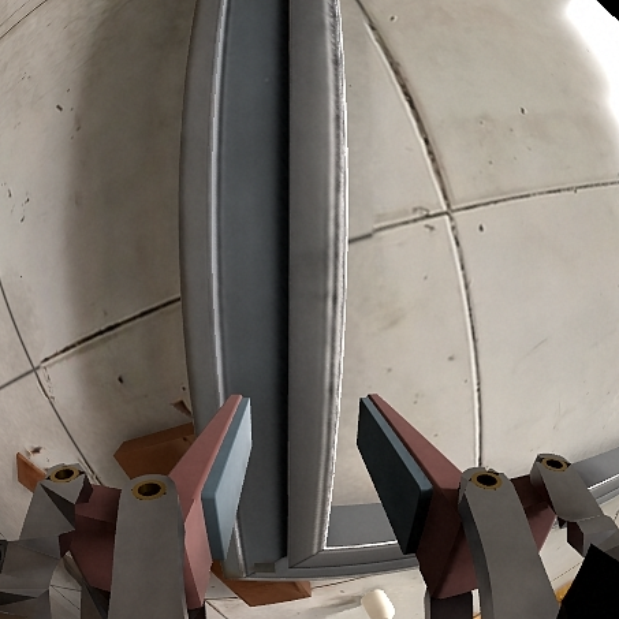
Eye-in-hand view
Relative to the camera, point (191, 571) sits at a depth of 3.8 cm.
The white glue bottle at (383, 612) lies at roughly 21.4 cm from the camera.
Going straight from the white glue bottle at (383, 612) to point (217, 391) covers 30.2 cm.
